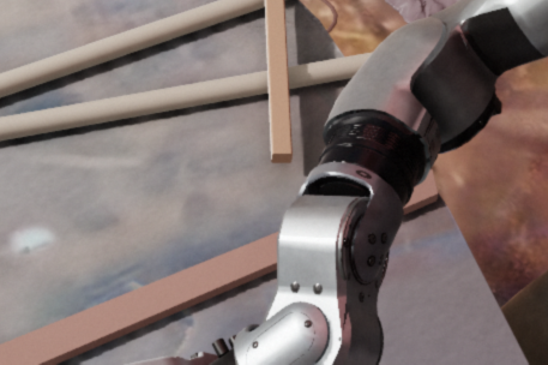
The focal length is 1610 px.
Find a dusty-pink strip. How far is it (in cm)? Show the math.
Pixel: (128, 309)
Opposite edges: (119, 296), (133, 331)
Apparent span = sqrt((133 - 119)**2 + (331 - 296)**2) = 38 px
Physical span ~ 2.4 cm
Depth = focal length * physical span / apparent span = 1610 * 2.4 / 38 = 101.7 cm
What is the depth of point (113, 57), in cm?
116.0
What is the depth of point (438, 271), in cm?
108.8
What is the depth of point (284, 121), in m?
1.119
